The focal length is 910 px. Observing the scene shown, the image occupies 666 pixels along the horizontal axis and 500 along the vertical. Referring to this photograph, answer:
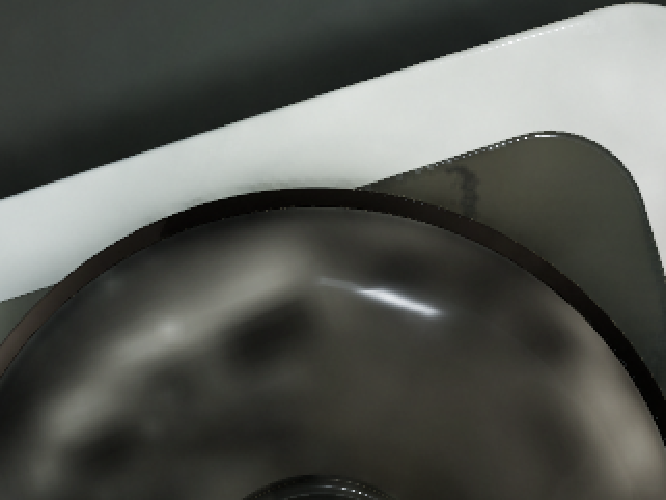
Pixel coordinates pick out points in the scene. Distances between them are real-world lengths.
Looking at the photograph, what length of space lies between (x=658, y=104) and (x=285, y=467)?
0.252 ft

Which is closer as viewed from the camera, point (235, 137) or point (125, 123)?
point (235, 137)

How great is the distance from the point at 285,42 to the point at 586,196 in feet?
0.209

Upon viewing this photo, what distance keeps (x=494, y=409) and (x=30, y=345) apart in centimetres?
6.7

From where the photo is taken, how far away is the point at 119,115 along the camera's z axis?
0.553 ft

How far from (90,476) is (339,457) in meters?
0.035

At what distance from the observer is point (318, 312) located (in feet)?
0.414

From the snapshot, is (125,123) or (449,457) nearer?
(449,457)

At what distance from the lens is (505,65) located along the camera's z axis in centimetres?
13.8

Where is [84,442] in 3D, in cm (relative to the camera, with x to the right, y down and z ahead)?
(-3.5, 2.7, 12.4)

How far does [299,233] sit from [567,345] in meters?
0.041

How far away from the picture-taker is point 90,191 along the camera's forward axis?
0.135 metres

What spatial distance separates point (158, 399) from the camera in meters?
0.124

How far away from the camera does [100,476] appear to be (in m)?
0.124

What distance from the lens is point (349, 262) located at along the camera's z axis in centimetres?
12.8

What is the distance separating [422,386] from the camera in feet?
0.414

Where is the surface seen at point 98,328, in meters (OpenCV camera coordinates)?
(-0.033, 0.011, 0.126)

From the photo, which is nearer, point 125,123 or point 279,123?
point 279,123

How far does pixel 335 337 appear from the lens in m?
0.126

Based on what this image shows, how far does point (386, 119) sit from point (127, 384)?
5.4 centimetres

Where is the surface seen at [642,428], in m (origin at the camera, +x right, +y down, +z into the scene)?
(0.044, 0.026, 0.133)
